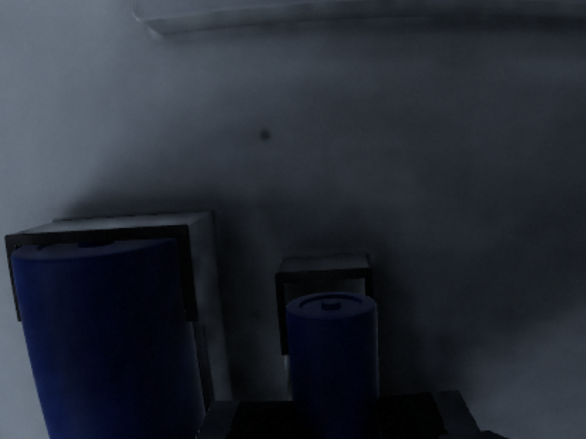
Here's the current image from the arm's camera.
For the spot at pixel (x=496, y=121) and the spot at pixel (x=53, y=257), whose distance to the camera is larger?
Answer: The spot at pixel (x=496, y=121).
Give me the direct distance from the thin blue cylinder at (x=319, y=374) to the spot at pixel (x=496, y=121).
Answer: 0.064 metres.
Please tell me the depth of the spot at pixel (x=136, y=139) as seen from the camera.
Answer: 0.110 metres.
